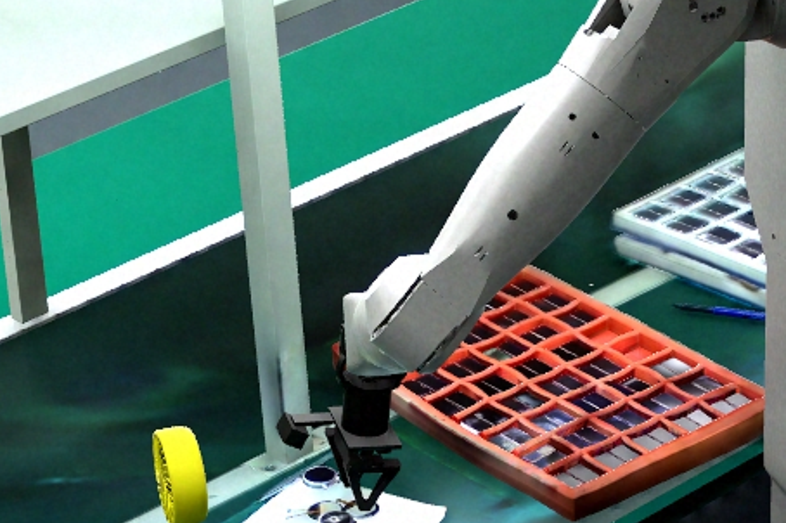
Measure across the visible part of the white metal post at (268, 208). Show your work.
Real size ≈ 6.1 cm
Edge pixels: (242, 211), (292, 206)
Size in pixels = √((292 - 242)² + (211 - 206)²) = 50 px
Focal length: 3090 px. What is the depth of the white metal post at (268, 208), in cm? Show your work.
Depth = focal length × real size / size in pixels = 3090 × 6.1 / 50 = 377.0 cm
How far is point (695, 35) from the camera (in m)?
3.10
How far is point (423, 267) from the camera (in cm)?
318.5
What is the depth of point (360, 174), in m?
4.58
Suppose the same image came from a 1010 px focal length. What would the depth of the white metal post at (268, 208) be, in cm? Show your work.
Depth = focal length × real size / size in pixels = 1010 × 6.1 / 50 = 123.2 cm
